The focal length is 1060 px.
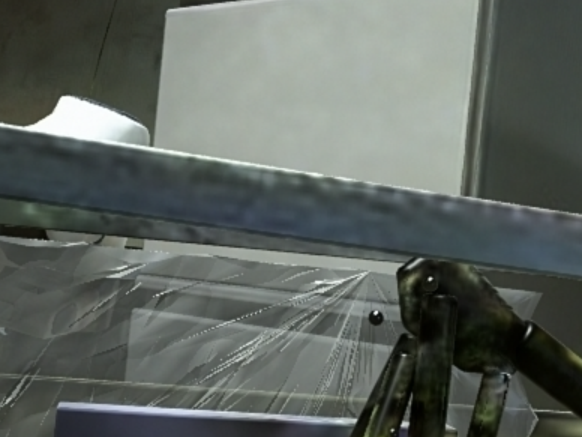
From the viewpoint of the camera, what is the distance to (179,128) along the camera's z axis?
41.98 inches

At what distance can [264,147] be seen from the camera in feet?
3.225

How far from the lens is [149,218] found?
18.5cm

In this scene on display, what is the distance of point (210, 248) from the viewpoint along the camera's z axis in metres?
1.019

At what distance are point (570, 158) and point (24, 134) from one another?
83.6cm

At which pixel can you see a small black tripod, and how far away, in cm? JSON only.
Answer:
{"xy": [473, 332], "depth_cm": 34.1}

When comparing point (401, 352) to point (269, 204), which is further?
point (401, 352)

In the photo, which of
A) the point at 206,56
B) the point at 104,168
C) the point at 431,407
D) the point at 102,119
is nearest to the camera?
the point at 104,168

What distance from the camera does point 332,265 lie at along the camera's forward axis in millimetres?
913

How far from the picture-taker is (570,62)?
0.952 meters

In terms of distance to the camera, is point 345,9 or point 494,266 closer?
point 494,266

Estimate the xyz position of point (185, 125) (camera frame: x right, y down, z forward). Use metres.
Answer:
(-0.103, -0.091, 1.061)

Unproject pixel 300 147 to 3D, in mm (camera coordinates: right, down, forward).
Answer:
(9, -63, 952)

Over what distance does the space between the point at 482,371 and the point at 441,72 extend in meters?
0.537

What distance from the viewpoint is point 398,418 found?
0.327 meters

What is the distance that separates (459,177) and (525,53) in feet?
0.461

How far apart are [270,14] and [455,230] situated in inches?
32.46

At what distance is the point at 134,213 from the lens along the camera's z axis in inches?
7.25
